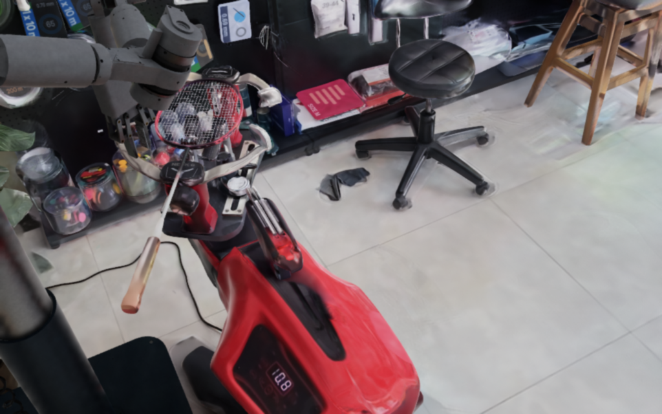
Query: Does the clear tub @ (32, 166) sit beyond the 200 cm mark from the camera?
Result: yes
Query: How much extra distance from the camera does the spot at pixel (154, 231) have compared with the spot at pixel (42, 77)?
Result: ~46 cm
Query: What's the range from the camera to the spot at pixel (291, 274)?
Result: ~134 cm
Query: Tell me how far into the scene the flat red package @ (324, 101) sits, measured from the camera.
Result: ~310 cm
Query: Looking at this photo, what's the depth of the black swivel stool @ (447, 74)?
Result: ~255 cm
